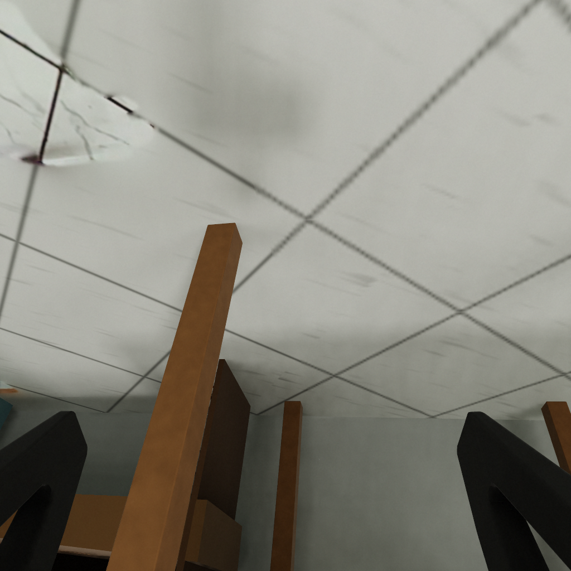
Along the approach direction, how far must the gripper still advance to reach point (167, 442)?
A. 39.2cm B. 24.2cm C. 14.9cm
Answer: B. 24.2cm
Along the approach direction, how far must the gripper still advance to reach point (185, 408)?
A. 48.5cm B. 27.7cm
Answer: B. 27.7cm
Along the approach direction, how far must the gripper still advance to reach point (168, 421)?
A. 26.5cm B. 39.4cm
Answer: A. 26.5cm
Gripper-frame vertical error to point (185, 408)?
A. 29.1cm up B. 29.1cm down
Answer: B. 29.1cm down
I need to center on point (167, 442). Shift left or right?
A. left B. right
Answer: A. left
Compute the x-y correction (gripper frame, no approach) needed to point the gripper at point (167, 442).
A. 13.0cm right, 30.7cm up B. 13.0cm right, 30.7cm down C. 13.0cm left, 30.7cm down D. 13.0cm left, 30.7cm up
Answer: C. 13.0cm left, 30.7cm down
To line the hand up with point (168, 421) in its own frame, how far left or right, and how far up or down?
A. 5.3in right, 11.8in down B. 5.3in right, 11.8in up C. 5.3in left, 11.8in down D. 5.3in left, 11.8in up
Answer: C. 5.3in left, 11.8in down
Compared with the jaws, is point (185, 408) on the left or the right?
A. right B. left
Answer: B. left
